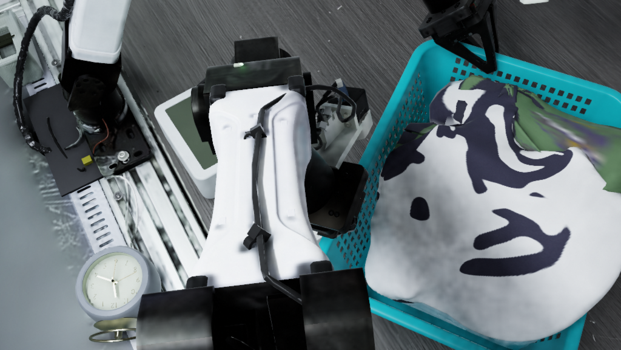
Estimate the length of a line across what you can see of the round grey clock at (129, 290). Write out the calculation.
Physical span ≈ 8.9 cm
Opposite edges: (80, 306), (160, 281)
Span in pixels = √((160 − 80)² + (306 − 281)²) = 84 px
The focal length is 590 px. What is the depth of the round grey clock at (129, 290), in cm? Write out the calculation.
Distance from the camera = focal length × physical span ÷ span in pixels = 590 × 8.9 ÷ 84 = 62.5 cm
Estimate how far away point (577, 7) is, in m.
0.89
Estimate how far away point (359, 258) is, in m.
0.69
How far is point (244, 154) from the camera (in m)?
0.33
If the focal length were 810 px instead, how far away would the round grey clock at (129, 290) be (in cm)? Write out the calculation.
Distance from the camera = focal length × physical span ÷ span in pixels = 810 × 8.9 ÷ 84 = 85.8 cm
